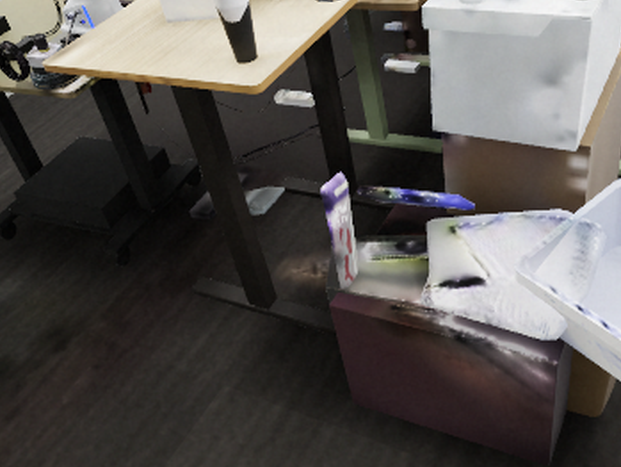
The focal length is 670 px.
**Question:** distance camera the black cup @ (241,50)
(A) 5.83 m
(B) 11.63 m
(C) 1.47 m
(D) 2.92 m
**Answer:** C

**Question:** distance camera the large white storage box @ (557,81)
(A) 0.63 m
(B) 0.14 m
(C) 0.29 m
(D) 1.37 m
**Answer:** D

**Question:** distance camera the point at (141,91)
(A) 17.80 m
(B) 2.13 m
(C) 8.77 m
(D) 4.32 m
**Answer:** B

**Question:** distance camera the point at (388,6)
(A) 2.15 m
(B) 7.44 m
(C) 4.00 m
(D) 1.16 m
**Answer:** A

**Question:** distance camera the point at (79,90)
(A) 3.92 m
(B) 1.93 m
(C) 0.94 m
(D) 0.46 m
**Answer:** B

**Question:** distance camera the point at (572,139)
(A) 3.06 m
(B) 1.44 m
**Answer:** B

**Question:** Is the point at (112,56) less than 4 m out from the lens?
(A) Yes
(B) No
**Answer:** A

